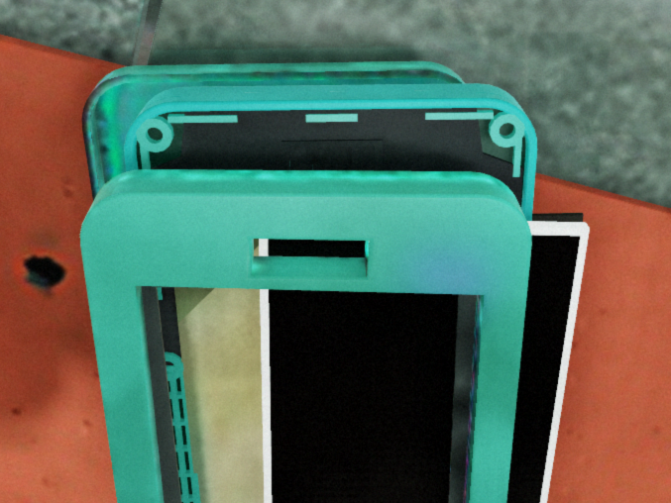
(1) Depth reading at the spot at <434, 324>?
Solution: 10.9 centimeters
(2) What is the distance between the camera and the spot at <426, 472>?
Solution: 12.1 centimeters
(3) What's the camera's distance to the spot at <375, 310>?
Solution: 10.9 centimeters
